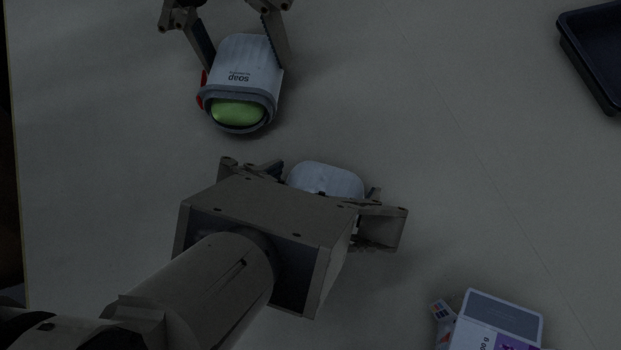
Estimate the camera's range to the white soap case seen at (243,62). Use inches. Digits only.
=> 19
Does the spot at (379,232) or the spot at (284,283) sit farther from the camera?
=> spot at (379,232)
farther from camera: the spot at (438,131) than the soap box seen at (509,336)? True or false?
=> true
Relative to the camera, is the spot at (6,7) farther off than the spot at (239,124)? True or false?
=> true
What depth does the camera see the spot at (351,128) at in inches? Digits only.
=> 19
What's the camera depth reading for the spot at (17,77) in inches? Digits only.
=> 21
